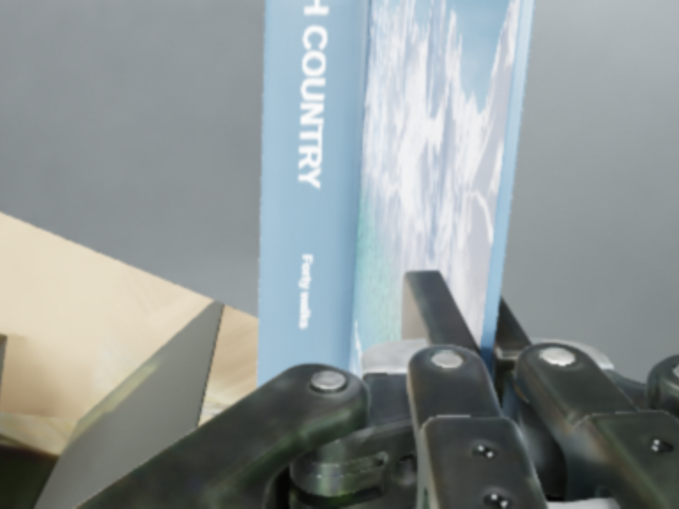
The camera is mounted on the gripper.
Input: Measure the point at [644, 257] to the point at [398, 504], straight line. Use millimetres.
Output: 549 mm
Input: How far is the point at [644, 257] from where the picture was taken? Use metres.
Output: 0.626 m
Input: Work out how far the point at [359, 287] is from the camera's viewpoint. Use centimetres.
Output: 32.6 cm
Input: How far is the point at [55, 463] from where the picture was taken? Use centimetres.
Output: 132.0 cm
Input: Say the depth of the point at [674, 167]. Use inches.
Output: 23.8 in
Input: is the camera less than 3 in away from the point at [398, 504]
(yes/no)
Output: no
